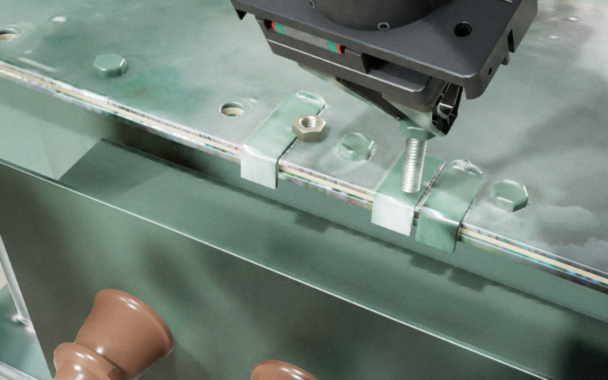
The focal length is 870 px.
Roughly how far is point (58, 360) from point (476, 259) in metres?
0.244

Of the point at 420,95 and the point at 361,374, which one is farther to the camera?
the point at 361,374

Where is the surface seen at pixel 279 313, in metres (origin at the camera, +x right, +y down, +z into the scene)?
(-0.013, 0.064, 0.451)

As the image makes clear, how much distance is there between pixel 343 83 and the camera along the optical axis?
1.068ft

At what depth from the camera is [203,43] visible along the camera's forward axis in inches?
19.74

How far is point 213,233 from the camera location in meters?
0.502

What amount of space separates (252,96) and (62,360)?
18.7 cm

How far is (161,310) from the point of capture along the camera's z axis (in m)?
0.509

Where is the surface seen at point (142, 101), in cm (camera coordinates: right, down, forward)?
(-8.5, -4.6, 45.5)

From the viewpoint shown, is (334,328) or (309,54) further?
(334,328)

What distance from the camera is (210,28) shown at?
20.26 inches

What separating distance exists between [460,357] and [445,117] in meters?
0.116

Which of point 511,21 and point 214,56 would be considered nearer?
point 511,21

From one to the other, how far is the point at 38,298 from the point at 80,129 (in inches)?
4.57

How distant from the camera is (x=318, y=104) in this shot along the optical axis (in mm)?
453

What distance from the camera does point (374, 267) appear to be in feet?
1.583

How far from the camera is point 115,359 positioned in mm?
498

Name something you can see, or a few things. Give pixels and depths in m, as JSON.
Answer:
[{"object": "green bolt", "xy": [404, 125], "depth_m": 0.373}, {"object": "metal hex nut", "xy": [310, 119], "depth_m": 0.437}]
